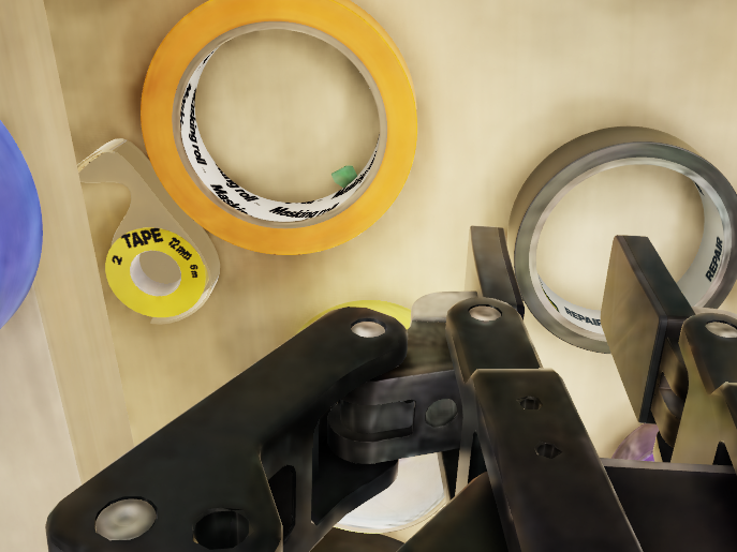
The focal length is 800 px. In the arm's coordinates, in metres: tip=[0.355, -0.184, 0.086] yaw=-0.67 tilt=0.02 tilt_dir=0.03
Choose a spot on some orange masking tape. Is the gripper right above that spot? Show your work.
Orange masking tape: pixel (309, 233)
Where the gripper would land: (489, 98)
Gap right in the image ≈ -0.071 m
Gap up in the image ≈ -0.054 m
Image right, in the arm's axes = (cos(yaw), sin(yaw)) = (cos(-0.67), sin(-0.67)) = (0.784, -0.621)
Image up, in the arm's axes = (-sin(yaw), cos(yaw)) = (0.621, 0.784)
Move = gap right · image right + gap up · image up = -0.071 · (0.784, -0.621) + (-0.054) · (0.621, 0.784) = (-0.089, 0.002) m
New position = tip + move = (0.355, -0.184) + (-0.089, 0.002) = (0.266, -0.182) m
Distance to move = √((-0.089)² + 0.002²) = 0.089 m
Lined up (within 0.02 m)? 0.089 ≥ 0.02, so no
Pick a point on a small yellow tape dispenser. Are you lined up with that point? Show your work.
Small yellow tape dispenser: pixel (158, 238)
Where the gripper would land: (489, 98)
Gap right in the image ≈ -0.136 m
Gap up in the image ≈ -0.064 m
Image right, in the arm's axes = (cos(yaw), sin(yaw)) = (cos(-0.67), sin(-0.67)) = (0.784, -0.621)
Image up, in the arm's axes = (-sin(yaw), cos(yaw)) = (0.621, 0.784)
Move = gap right · image right + gap up · image up = -0.136 · (0.784, -0.621) + (-0.064) · (0.621, 0.784) = (-0.146, 0.034) m
New position = tip + move = (0.355, -0.184) + (-0.146, 0.034) = (0.209, -0.150) m
Distance to move = √((-0.146)² + 0.034²) = 0.150 m
Lined up (within 0.02 m)? 0.150 ≥ 0.02, so no
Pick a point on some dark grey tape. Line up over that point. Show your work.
Dark grey tape: pixel (562, 174)
Where the gripper would land: (489, 98)
Gap right in the image ≈ 0.028 m
Gap up in the image ≈ -0.022 m
Image right, in the arm's axes = (cos(yaw), sin(yaw)) = (cos(-0.67), sin(-0.67)) = (0.784, -0.621)
Image up, in the arm's axes = (-sin(yaw), cos(yaw)) = (0.621, 0.784)
Move = gap right · image right + gap up · image up = 0.028 · (0.784, -0.621) + (-0.022) · (0.621, 0.784) = (0.008, -0.035) m
New position = tip + move = (0.355, -0.184) + (0.008, -0.035) = (0.363, -0.219) m
Distance to move = √(0.008² + (-0.035)²) = 0.036 m
Lined up already (within 0.02 m)? 0.036 ≥ 0.02, so no
